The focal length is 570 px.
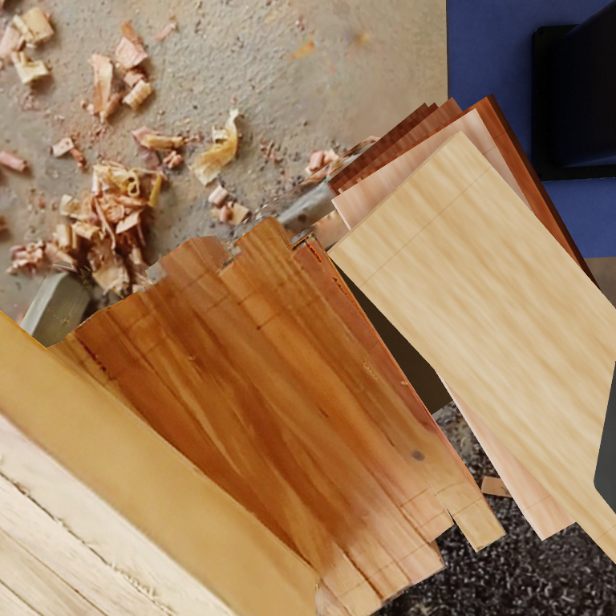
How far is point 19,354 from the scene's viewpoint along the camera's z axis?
29.1cm

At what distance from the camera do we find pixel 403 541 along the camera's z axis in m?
0.327

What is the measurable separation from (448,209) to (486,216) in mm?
16

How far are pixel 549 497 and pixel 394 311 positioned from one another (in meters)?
0.128

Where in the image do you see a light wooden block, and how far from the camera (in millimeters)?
(502, 330), 243 millimeters

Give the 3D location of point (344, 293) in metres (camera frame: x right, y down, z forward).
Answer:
(0.020, -0.008, 0.305)

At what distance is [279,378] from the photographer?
1.031 ft

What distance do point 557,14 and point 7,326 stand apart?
30.63 inches

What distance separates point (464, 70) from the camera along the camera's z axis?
2.509 ft

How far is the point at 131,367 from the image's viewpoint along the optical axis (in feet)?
1.043

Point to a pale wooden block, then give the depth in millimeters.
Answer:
(70, 552), 250 millimeters

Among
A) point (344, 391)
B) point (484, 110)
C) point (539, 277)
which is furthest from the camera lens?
point (344, 391)

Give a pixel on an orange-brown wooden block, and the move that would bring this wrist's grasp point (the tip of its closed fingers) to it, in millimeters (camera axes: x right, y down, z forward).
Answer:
(188, 278), offset (-63, -28, 239)

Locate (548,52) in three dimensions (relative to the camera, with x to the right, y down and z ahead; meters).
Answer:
(0.318, -0.338, 0.749)

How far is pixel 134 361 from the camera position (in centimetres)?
31.7

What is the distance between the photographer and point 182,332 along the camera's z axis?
12.87 inches

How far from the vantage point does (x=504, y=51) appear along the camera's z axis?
76.1 cm

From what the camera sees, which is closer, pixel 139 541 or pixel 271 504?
pixel 139 541

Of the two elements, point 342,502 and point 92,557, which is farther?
point 342,502

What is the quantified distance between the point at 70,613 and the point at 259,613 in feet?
0.279
